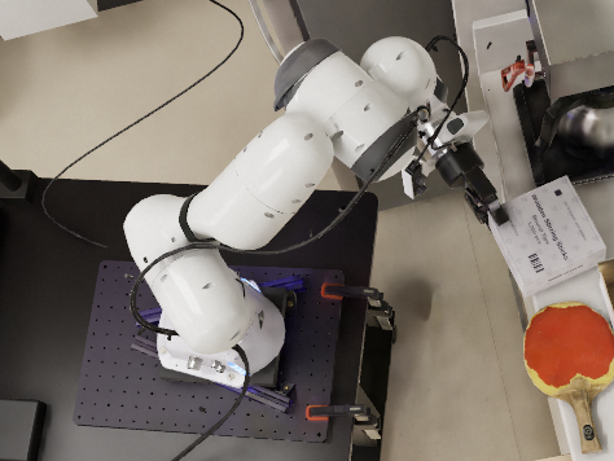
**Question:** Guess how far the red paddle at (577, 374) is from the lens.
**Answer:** 5.8 ft

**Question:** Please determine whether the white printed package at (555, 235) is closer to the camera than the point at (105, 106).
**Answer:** yes

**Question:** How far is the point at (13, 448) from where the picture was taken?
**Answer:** 6.3 ft

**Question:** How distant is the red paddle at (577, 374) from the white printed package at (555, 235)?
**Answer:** 0.8 ft

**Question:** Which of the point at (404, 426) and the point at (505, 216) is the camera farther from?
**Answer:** the point at (404, 426)

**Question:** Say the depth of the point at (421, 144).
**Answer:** 6.3 ft

